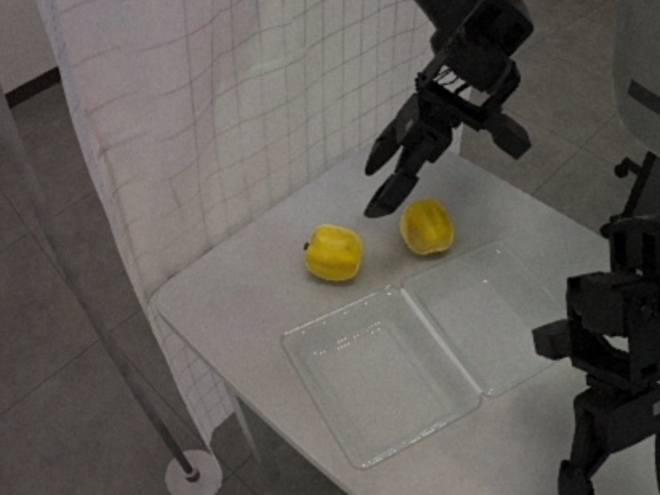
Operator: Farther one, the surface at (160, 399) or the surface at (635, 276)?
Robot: surface at (160, 399)
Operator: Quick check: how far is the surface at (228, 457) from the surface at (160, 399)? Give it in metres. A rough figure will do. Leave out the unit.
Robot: 0.3
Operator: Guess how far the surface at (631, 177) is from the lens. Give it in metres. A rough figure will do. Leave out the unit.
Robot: 2.2
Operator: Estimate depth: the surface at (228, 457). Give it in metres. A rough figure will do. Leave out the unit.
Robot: 1.5
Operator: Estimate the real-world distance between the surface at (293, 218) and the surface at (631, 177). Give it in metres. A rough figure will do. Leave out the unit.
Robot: 1.7
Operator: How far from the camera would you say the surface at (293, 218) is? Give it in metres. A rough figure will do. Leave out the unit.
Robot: 1.0
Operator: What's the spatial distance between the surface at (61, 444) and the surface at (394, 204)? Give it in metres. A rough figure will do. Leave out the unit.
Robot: 1.3
